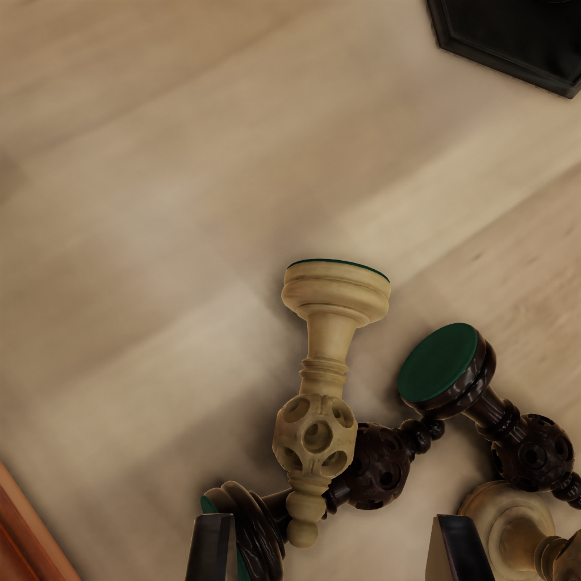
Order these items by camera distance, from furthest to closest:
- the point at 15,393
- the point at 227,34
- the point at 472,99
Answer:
the point at 472,99 → the point at 227,34 → the point at 15,393

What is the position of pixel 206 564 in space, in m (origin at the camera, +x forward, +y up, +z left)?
(0.106, -0.047, 0.014)

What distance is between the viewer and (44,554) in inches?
5.44

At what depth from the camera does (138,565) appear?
0.514 ft

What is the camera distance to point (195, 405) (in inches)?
6.44

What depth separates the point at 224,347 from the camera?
0.548 ft

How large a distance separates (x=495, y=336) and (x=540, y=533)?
5.7cm

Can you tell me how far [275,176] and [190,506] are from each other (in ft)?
0.304

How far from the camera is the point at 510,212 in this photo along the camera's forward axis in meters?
0.197

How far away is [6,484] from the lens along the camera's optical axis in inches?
5.54

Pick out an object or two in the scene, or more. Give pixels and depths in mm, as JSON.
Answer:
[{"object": "light pawn", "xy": [321, 430], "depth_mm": 144}]

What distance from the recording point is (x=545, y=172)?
202 mm

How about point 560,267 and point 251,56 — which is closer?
point 251,56

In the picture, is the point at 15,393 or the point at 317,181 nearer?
the point at 15,393

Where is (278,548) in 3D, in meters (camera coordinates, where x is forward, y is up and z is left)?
(0.141, -0.059, 0.003)

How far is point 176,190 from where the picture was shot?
0.547 ft

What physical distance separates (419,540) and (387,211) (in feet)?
0.318

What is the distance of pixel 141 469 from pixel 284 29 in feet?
0.424
